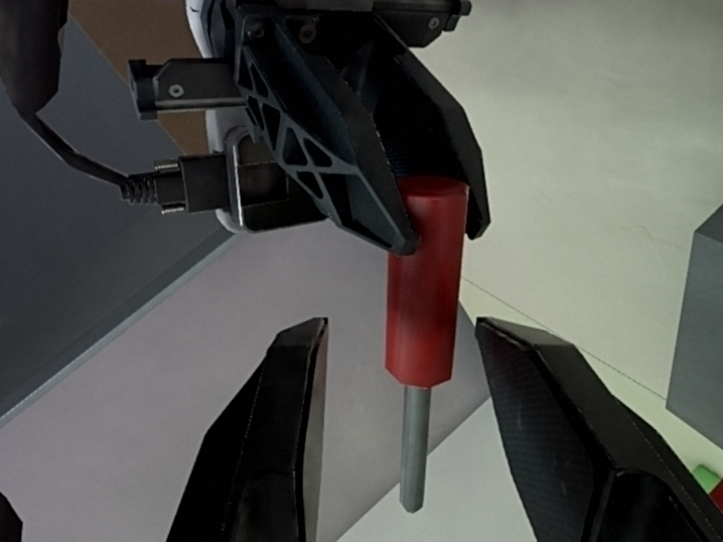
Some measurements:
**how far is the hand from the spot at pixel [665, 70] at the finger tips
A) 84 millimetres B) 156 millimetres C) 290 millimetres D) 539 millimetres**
B)

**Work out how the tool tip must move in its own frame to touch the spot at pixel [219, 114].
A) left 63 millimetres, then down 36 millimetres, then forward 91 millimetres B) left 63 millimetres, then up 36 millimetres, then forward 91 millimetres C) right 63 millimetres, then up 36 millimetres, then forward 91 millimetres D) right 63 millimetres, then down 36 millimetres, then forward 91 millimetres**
B)

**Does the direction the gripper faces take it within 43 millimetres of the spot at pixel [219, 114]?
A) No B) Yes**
A)

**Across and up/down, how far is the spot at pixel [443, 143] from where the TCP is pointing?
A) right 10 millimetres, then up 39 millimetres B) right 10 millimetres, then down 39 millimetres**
A)

